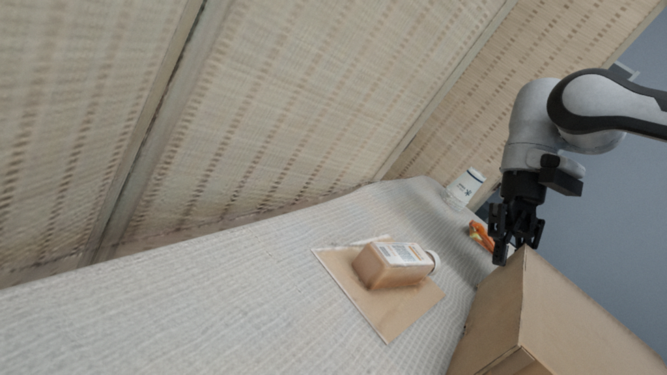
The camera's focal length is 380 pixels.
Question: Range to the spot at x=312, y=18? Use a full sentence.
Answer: From the lens, the spot at x=312, y=18 is about 51 cm away.

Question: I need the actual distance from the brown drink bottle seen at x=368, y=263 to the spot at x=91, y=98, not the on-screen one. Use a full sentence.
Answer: The straight-line distance between the brown drink bottle seen at x=368, y=263 and the spot at x=91, y=98 is 36 cm.

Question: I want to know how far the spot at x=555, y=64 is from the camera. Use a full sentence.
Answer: The depth of the spot at x=555, y=64 is 104 cm.

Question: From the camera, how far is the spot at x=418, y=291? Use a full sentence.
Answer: The image puts the spot at x=418, y=291 at a depth of 57 cm.

